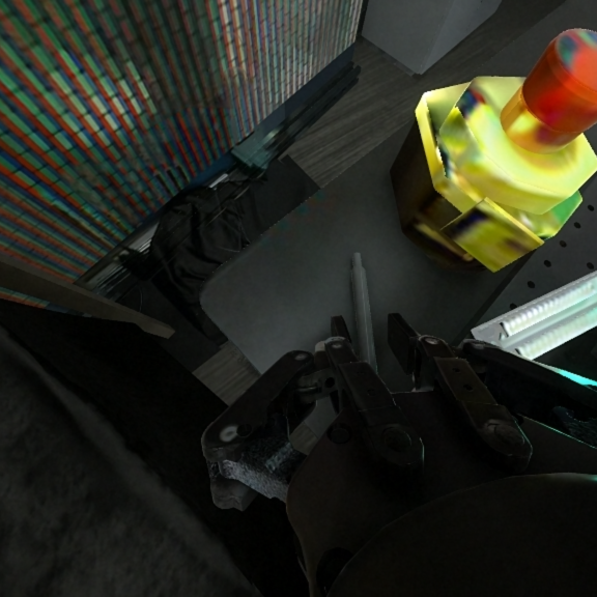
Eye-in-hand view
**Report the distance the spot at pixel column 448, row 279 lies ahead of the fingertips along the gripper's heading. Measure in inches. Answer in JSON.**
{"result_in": 1.6}

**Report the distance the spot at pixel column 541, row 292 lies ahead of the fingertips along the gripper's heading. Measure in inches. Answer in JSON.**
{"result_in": 1.1}

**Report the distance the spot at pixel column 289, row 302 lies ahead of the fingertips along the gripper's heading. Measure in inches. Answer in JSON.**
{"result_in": 0.8}

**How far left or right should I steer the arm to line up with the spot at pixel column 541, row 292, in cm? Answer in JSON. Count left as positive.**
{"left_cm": -13.3}

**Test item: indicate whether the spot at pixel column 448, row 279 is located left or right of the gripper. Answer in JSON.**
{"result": "right"}

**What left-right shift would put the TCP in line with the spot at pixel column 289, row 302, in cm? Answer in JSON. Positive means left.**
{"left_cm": 5.0}

